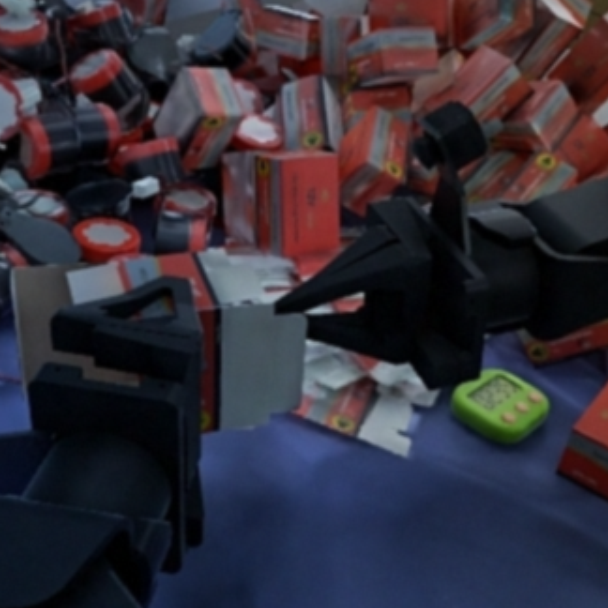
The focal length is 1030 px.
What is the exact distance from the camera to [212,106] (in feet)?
2.893

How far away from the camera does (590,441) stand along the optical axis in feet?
2.273

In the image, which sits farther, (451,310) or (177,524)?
(451,310)

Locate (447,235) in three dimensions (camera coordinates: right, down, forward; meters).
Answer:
(0.078, -0.037, 0.550)

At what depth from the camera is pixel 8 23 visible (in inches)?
35.15

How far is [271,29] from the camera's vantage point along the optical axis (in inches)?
41.25

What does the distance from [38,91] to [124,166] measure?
94 mm

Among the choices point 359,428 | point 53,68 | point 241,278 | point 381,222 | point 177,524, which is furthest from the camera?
point 53,68

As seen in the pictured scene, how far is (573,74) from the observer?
0.923 meters

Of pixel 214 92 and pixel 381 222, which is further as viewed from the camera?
pixel 214 92

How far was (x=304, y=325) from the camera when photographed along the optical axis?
0.520 meters

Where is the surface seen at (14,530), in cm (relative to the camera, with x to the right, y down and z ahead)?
(-10.5, 8.2, 38.6)

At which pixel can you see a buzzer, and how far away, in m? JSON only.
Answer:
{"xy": [44, 248], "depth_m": 0.770}

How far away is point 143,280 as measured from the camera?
20.42 inches

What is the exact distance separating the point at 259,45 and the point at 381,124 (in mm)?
225

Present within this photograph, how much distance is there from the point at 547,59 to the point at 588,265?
49.0cm

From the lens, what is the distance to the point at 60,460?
1.418ft

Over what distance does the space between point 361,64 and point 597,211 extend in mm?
412
